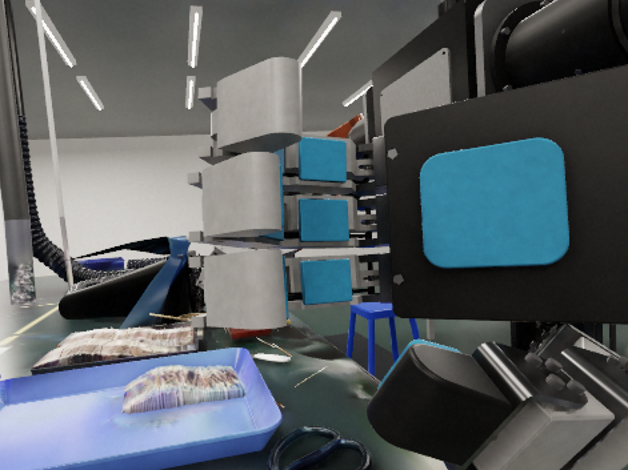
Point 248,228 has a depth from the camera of 12.8 centimeters.
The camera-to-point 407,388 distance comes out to 10.3 centimeters.
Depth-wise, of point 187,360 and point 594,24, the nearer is point 594,24.
